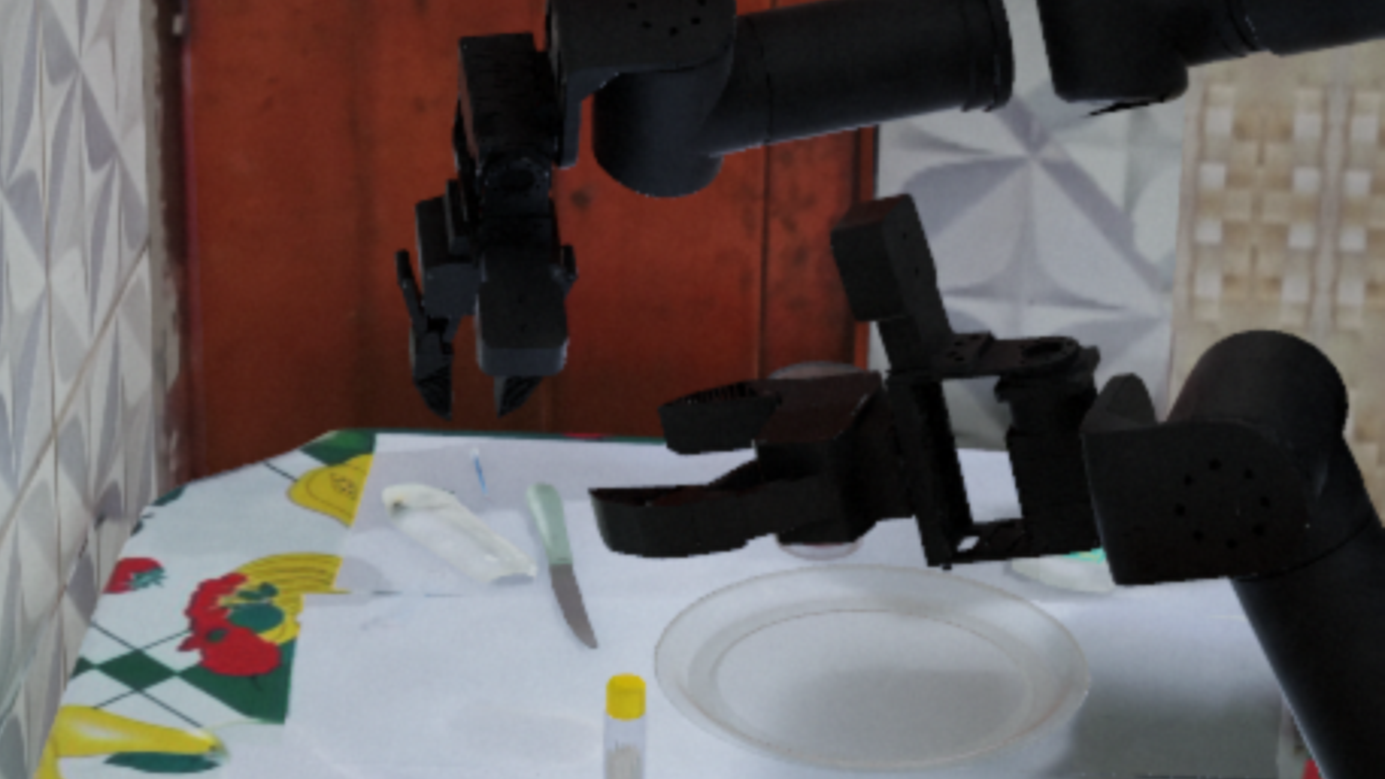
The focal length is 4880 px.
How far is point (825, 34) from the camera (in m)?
2.721
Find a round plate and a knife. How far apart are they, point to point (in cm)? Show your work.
Round plate: pixel (892, 638), depth ~ 272.1 cm
Knife: pixel (550, 510), depth ~ 285.7 cm
Offset across the image ~ 20.4 cm
Depth offset = 285.7 - 272.1 = 13.6 cm
Straight-line distance = sqrt(offset across the image**2 + depth offset**2) = sqrt(20.4**2 + 13.6**2) = 24.5 cm
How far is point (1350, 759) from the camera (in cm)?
224.6
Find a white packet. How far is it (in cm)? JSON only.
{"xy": [477, 550], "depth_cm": 280.8}
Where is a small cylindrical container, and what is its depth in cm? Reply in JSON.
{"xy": [631, 750], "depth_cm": 249.1}
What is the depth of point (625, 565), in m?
2.817
